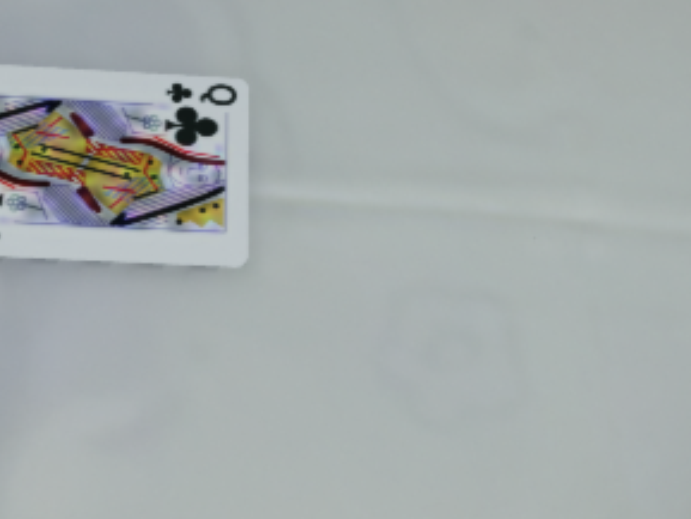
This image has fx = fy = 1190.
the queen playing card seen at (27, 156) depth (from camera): 31 centimetres
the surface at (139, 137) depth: 32 centimetres
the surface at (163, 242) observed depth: 31 centimetres
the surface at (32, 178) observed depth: 31 centimetres
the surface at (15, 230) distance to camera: 30 centimetres
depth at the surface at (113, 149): 31 centimetres
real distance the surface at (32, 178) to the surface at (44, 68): 3 centimetres
